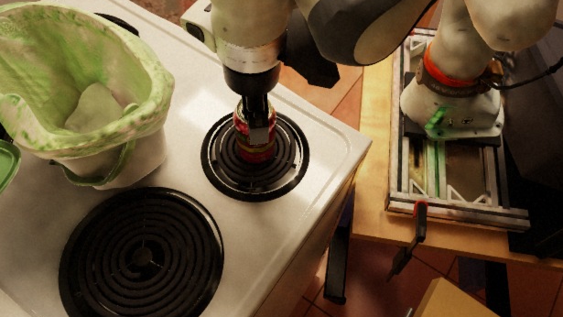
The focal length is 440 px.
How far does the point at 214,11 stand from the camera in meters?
0.462

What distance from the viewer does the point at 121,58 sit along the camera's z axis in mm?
654

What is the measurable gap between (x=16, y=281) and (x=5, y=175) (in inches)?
9.63

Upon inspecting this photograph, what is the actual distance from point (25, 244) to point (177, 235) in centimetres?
23.5

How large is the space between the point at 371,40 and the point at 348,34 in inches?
0.89

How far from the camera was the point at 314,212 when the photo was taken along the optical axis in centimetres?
71.3

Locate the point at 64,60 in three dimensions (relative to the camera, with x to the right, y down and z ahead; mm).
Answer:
(-359, -161, 718)

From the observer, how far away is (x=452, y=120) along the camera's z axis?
911mm

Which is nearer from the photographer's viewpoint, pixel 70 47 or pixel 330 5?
pixel 330 5

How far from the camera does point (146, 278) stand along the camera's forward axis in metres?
0.682

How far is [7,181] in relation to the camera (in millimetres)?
476

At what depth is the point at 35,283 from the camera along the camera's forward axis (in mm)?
645

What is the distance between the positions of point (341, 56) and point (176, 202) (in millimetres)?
422

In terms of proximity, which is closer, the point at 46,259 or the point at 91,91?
the point at 46,259

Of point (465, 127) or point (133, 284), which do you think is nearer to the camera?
point (133, 284)

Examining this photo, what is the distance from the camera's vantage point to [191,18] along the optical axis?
0.516m

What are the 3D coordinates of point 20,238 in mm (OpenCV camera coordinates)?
(-408, 125, 678)

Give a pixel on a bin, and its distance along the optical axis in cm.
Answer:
[33,51], 68.3 cm
